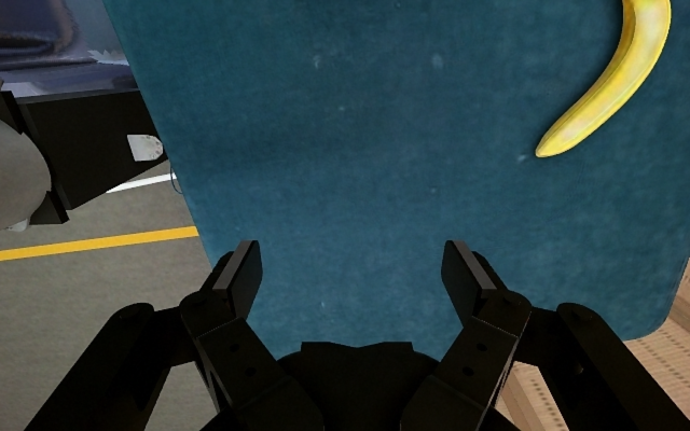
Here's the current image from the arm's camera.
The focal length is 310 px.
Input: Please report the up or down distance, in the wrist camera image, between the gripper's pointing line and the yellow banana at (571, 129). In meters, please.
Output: 0.016 metres up
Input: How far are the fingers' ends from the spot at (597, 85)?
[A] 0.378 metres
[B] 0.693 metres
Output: A
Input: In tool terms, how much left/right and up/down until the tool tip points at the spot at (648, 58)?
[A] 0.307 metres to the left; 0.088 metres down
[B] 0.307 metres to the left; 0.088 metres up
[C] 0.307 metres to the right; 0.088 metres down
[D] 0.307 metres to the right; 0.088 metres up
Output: D
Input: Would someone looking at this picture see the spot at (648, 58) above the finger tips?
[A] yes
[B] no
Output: A
